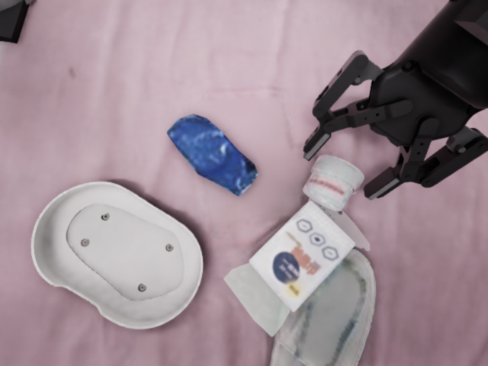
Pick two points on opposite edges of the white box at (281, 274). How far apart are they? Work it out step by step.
Real size ~ 16.0 cm
Edge pixels: (245, 308), (347, 216)
Apparent size = sqrt((347 - 245)**2 + (308 - 216)**2) = 137 px
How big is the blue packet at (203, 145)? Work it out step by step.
Real size ~ 11.3 cm
Edge pixels: (177, 119), (246, 188)
Apparent size = sqrt((246 - 177)**2 + (188 - 119)**2) = 98 px
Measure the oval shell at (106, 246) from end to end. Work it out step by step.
Real size ~ 17.1 cm
Edge pixels: (44, 209), (192, 299)
Apparent size = sqrt((192 - 44)**2 + (299 - 209)**2) = 173 px
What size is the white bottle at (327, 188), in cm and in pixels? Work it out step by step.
Real size ~ 4.6 cm
Edge pixels: (309, 178), (346, 200)
Apparent size = sqrt((346 - 309)**2 + (200 - 178)**2) = 43 px
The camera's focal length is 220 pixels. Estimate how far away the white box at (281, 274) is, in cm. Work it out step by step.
Distance = focal length * real size / apparent size = 220 * 16.0 / 137 = 25.7 cm
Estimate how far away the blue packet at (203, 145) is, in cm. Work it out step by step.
Distance = focal length * real size / apparent size = 220 * 11.3 / 98 = 25.4 cm
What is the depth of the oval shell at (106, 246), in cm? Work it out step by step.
Distance = focal length * real size / apparent size = 220 * 17.1 / 173 = 21.7 cm
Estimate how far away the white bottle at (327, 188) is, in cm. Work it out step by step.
Distance = focal length * real size / apparent size = 220 * 4.6 / 43 = 23.5 cm
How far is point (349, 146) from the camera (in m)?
0.295
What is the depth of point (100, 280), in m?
0.224
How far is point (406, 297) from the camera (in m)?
0.279
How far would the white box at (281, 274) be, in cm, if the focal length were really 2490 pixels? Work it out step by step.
Distance = focal length * real size / apparent size = 2490 * 16.0 / 137 = 290.8 cm
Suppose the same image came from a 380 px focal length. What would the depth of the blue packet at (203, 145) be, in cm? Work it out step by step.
Distance = focal length * real size / apparent size = 380 * 11.3 / 98 = 43.8 cm
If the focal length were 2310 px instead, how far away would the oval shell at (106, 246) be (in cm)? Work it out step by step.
Distance = focal length * real size / apparent size = 2310 * 17.1 / 173 = 228.3 cm
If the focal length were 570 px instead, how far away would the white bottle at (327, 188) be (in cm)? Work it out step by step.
Distance = focal length * real size / apparent size = 570 * 4.6 / 43 = 61.0 cm
